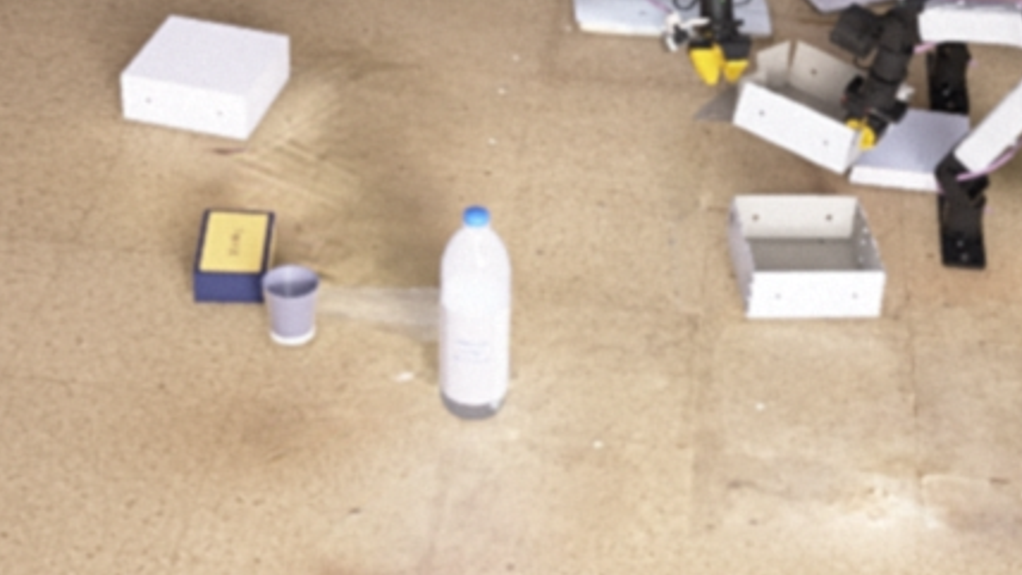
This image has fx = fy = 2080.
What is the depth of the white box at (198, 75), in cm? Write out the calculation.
Actual span ≈ 23.3 cm
Endpoints: (131, 63), (279, 90)
Span in the image = sqrt((279 - 131)^2 + (90 - 63)^2) = 150 px
Depth = focal length * actual span / span in the image = 2080 * 23.3 / 150 = 323.1 cm
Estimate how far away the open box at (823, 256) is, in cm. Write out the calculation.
Actual span ≈ 22.1 cm
Endpoints: (731, 256), (878, 256)
Span in the image = 878 - 731 = 147 px
Depth = focal length * actual span / span in the image = 2080 * 22.1 / 147 = 312.7 cm
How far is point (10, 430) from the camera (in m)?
2.673
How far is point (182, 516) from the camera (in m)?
2.581
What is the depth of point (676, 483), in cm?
273.7
